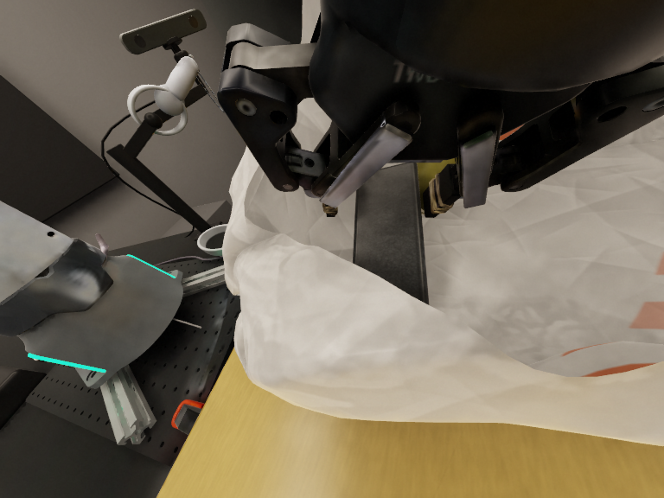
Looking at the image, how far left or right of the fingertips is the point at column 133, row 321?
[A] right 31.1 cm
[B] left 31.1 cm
[B]

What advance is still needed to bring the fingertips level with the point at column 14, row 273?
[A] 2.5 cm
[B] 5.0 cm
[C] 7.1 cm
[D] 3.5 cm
[D]

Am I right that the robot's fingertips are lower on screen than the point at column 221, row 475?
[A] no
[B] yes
[A]

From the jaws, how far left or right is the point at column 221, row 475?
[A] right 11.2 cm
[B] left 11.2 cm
[B]

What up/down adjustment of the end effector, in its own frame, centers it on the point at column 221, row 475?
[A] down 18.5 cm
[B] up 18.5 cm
[A]

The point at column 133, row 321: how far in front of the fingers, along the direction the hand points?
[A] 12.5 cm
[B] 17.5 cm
[A]

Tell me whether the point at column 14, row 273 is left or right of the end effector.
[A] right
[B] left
[B]

